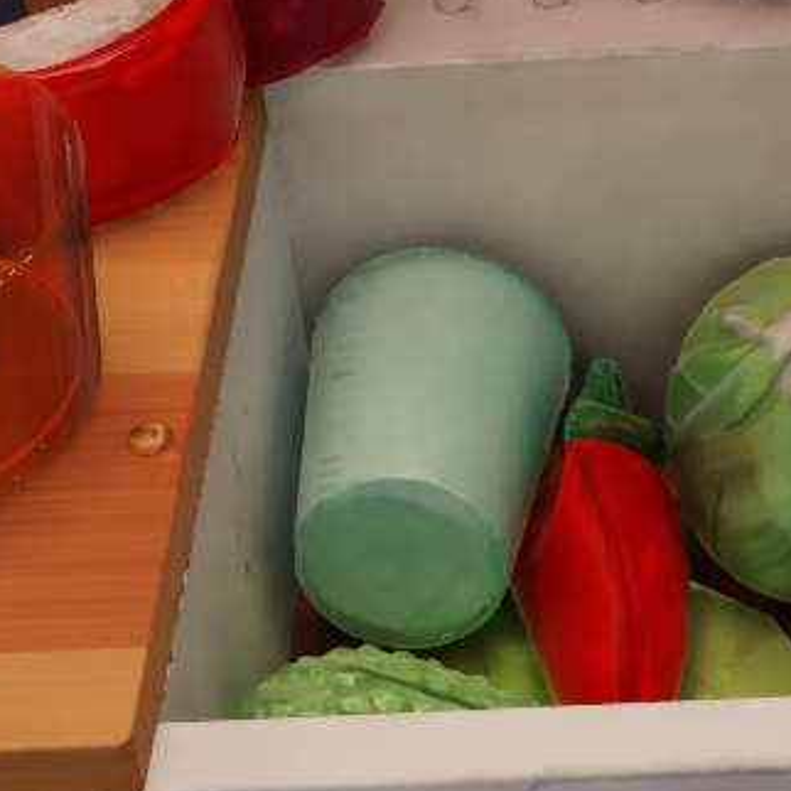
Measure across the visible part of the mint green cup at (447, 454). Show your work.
Actual size ≈ 4.4 cm
Edges: (307, 411), (537, 483)
Apparent size = √((537 - 307)² + (483 - 411)²) = 241 px
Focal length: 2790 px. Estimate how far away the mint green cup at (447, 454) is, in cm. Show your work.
Depth = focal length × actual size / apparent size = 2790 × 4.4 / 241 = 50.9 cm
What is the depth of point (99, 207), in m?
0.464
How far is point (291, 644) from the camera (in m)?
0.505
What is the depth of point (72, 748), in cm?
37.7
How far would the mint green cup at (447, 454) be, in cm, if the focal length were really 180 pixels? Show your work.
Depth = focal length × actual size / apparent size = 180 × 4.4 / 241 = 3.3 cm
